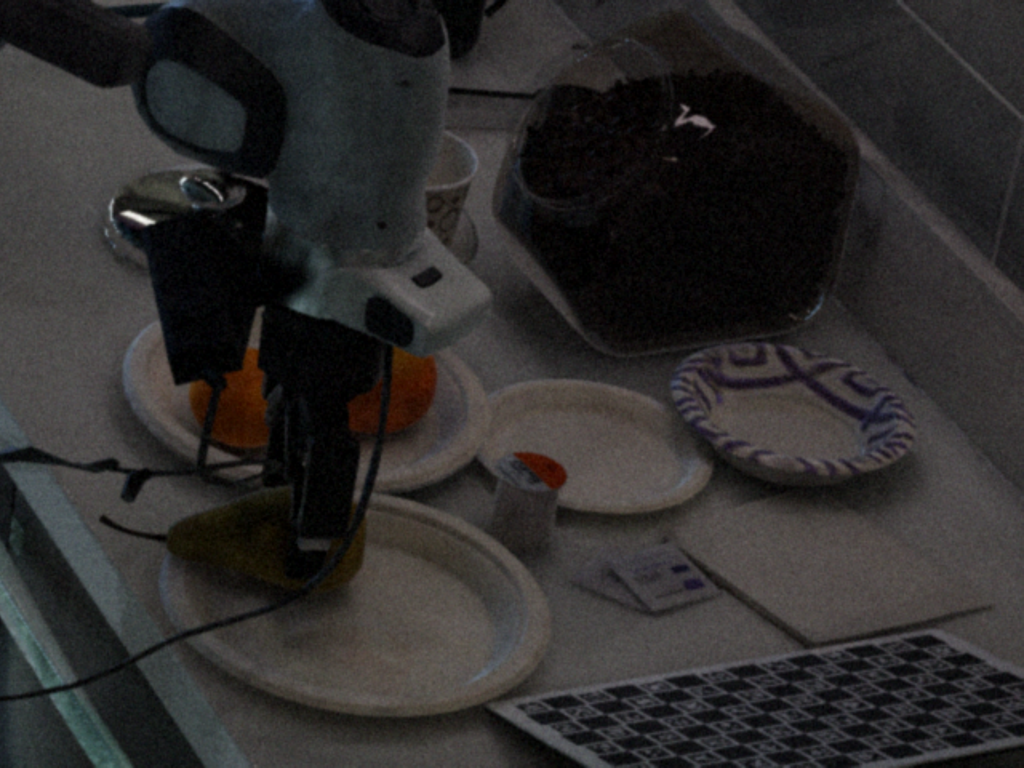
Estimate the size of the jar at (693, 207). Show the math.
Real span ~ 23.7 cm
Edges: (547, 61), (807, 321)
Span in the image = sqrt((807 - 547)**2 + (321 - 61)**2) = 368 px
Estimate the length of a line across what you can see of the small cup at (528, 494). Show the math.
Real span ~ 5.9 cm
Edges: (522, 551), (533, 452)
Span in the image = sqrt((533 - 522)**2 + (551 - 452)**2) = 100 px
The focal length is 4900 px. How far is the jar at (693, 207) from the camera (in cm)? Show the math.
Depth = focal length * real span / span in the image = 4900 * 23.7 / 368 = 315.6 cm
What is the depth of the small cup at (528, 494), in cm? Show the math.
Depth = focal length * real span / span in the image = 4900 * 5.9 / 100 = 289.1 cm
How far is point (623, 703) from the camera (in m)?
2.723
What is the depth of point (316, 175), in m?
2.631
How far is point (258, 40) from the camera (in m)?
2.630
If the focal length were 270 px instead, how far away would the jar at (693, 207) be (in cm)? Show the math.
Depth = focal length * real span / span in the image = 270 * 23.7 / 368 = 17.4 cm
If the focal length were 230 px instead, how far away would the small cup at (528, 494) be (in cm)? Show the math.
Depth = focal length * real span / span in the image = 230 * 5.9 / 100 = 13.6 cm
